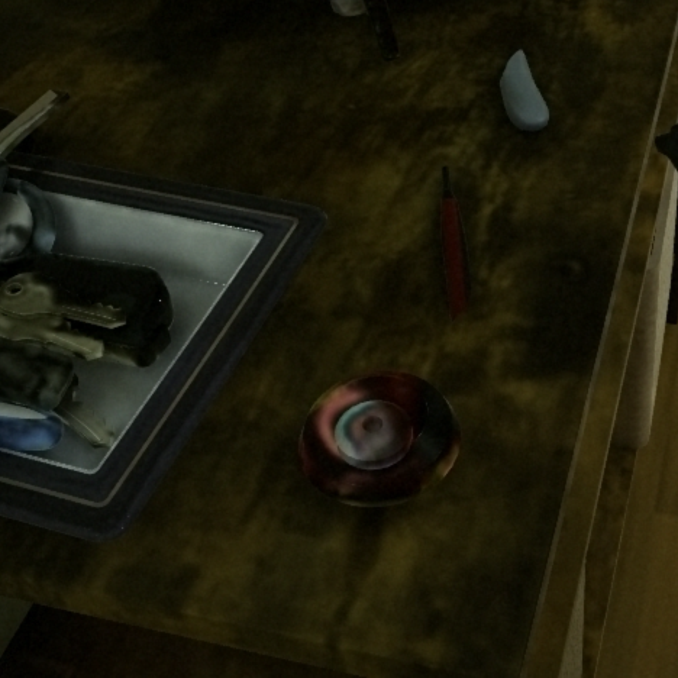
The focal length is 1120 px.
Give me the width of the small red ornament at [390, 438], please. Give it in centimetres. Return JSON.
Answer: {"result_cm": 4.7}
